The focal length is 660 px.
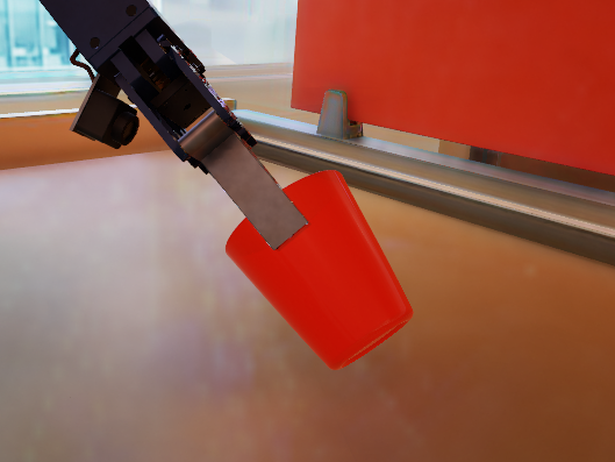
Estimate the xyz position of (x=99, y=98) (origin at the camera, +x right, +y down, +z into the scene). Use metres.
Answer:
(-0.107, -0.068, 0.332)

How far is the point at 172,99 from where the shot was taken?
31.9 cm

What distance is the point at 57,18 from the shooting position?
306 millimetres

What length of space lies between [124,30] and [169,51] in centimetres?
2.2

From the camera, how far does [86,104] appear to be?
1.088 ft

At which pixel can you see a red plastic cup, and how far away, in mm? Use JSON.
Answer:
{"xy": [359, 284], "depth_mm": 323}

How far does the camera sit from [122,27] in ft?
0.991

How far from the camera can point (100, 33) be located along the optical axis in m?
0.303

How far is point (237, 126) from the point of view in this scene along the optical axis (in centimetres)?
32.0

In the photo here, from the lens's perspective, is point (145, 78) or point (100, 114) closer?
point (145, 78)

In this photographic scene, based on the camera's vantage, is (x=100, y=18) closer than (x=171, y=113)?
Yes

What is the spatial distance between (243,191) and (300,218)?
1.21 inches

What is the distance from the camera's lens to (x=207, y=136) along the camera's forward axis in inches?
11.92

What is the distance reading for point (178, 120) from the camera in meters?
0.345

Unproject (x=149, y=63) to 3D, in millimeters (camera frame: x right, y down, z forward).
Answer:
(-78, -82, 319)

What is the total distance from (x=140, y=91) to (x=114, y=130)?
0.036 m

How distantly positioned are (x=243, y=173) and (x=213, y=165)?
0.016 metres
